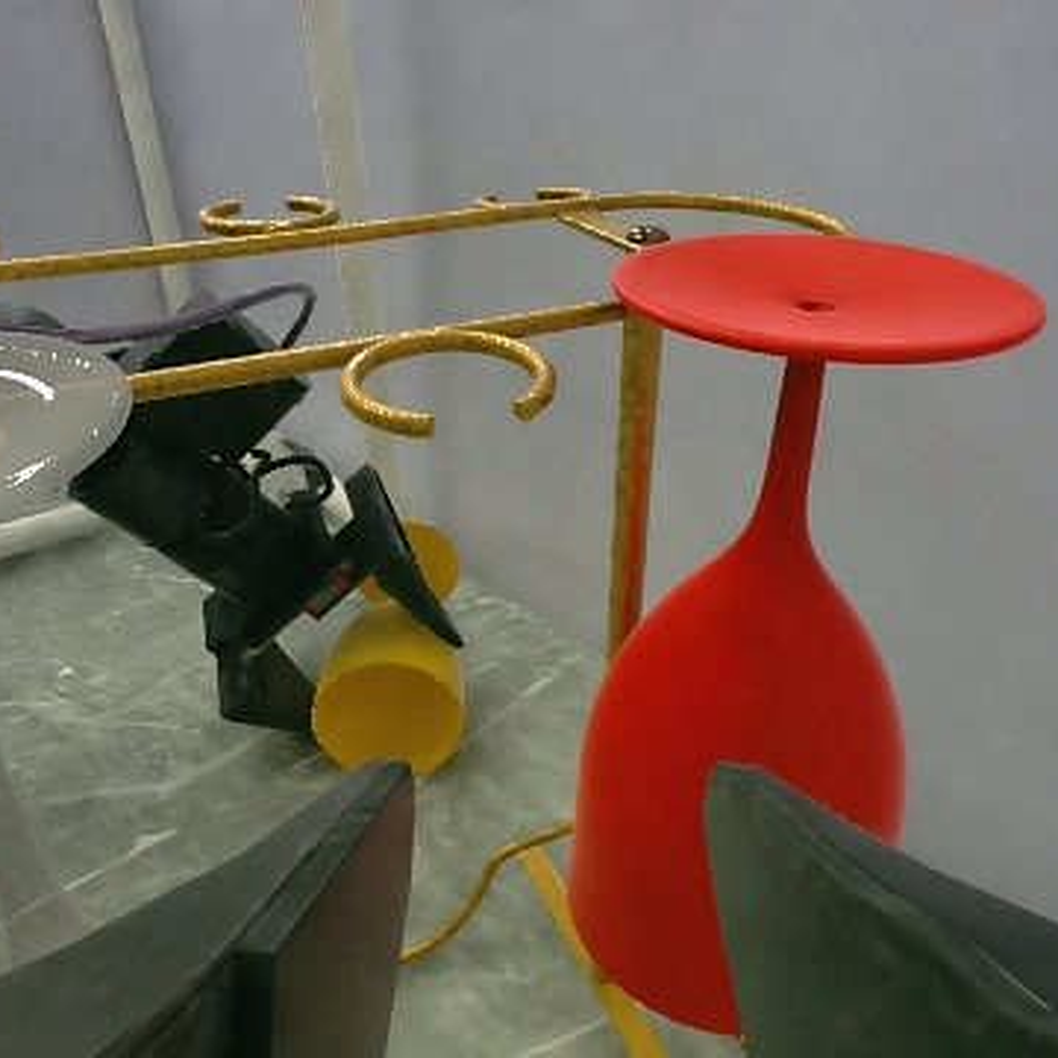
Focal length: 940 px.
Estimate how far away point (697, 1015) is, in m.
0.220
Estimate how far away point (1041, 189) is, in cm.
33.0
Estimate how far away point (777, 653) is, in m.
0.192
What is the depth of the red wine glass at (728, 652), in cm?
21.2
